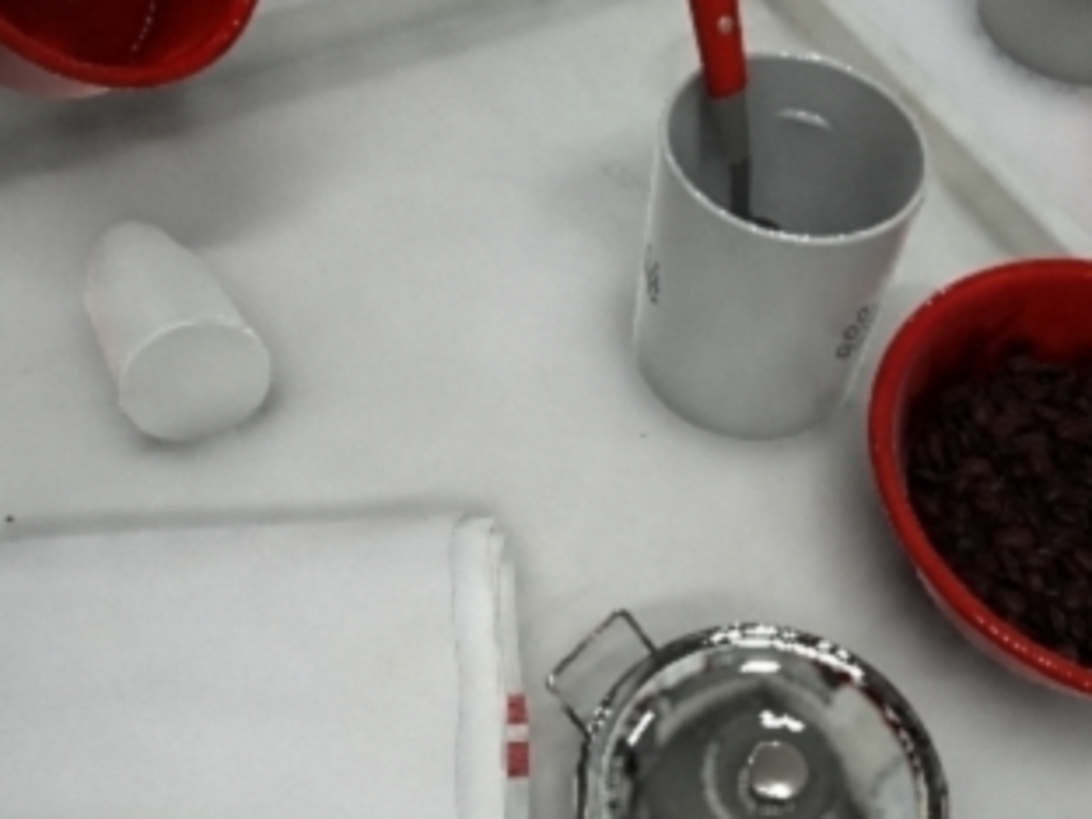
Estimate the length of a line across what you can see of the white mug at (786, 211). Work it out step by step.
Physical span ~ 12.2 cm
Edges: (758, 440), (806, 52)
Span in pixels = sqrt((806 - 758)**2 + (440 - 52)**2) = 391 px
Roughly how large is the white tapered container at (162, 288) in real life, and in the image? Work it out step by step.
Physical span ~ 7.7 cm
Edges: (91, 242), (232, 430)
Span in pixels = sqrt((232 - 91)**2 + (430 - 242)**2) = 235 px
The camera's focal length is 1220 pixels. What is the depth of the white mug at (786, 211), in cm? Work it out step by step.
Depth = focal length * physical span / span in pixels = 1220 * 12.2 / 391 = 38.1 cm
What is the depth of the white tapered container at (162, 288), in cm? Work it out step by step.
Depth = focal length * physical span / span in pixels = 1220 * 7.7 / 235 = 40.0 cm
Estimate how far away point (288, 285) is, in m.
0.426
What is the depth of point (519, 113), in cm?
48.5
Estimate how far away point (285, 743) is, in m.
0.314
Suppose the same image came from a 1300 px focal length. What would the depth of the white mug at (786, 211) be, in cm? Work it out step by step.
Depth = focal length * physical span / span in pixels = 1300 * 12.2 / 391 = 40.6 cm
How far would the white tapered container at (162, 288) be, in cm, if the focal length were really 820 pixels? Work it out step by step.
Depth = focal length * physical span / span in pixels = 820 * 7.7 / 235 = 26.9 cm
